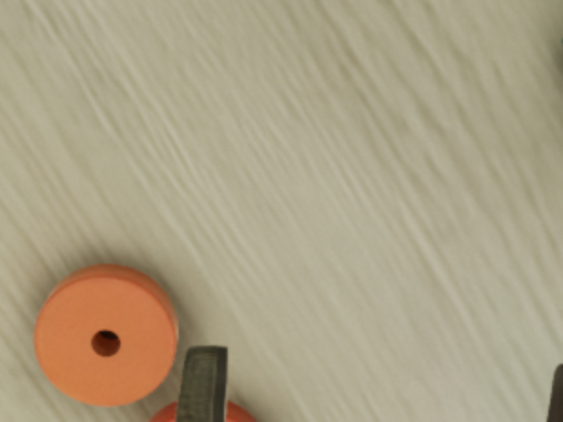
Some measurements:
please estimate depth for the orange disc at [128, 306]
1) 11.2 centimeters
2) 22.8 centimeters
3) 46.3 centimeters
2

does the camera sit more than 34 centimeters from pixel [235, 33]
1) No
2) Yes
1

pixel [188, 233] further than 50 centimeters from cam
1) Yes
2) No
2

